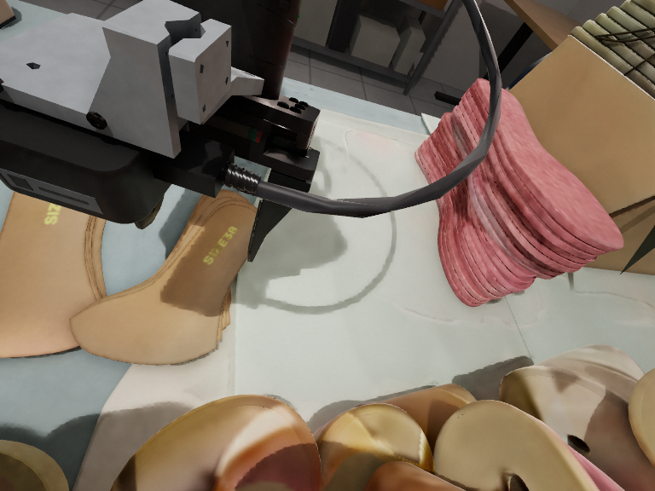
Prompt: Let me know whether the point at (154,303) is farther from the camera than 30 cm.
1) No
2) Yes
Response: 1

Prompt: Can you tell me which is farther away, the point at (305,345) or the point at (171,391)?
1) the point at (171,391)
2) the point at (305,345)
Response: 2

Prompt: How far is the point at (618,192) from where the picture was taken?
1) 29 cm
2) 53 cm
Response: 1

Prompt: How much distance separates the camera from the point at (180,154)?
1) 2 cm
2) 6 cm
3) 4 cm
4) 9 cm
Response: 4

